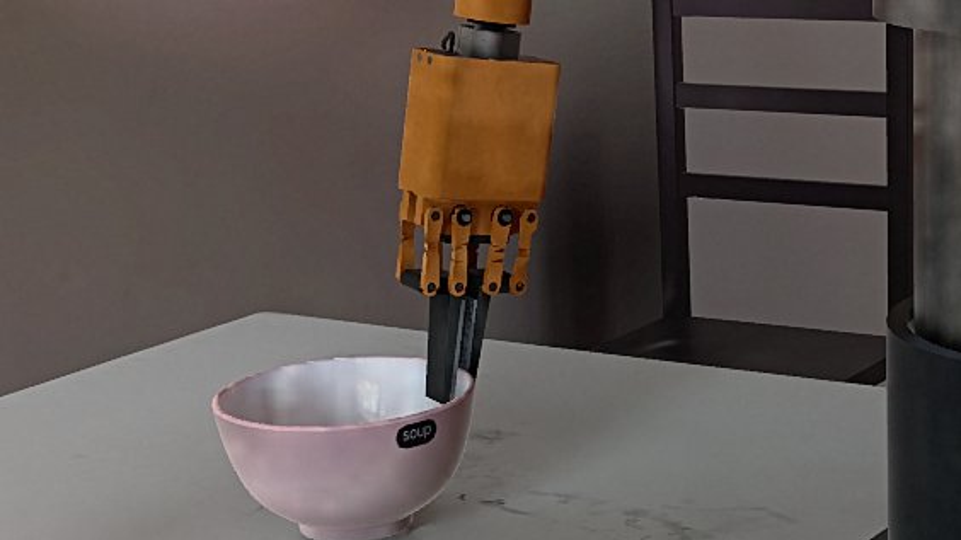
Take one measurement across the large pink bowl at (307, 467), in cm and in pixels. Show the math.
True span ~ 13.4 cm
Edges: (227, 449), (465, 449)
Span in the image = 465 - 227 = 238 px
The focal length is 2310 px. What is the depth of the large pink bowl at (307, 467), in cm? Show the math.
Distance from the camera = focal length * true span / span in the image = 2310 * 13.4 / 238 = 130.1 cm
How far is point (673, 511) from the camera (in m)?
1.373
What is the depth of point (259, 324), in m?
1.856
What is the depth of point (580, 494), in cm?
141.0
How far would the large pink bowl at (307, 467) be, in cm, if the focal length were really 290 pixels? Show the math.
Distance from the camera = focal length * true span / span in the image = 290 * 13.4 / 238 = 16.3 cm
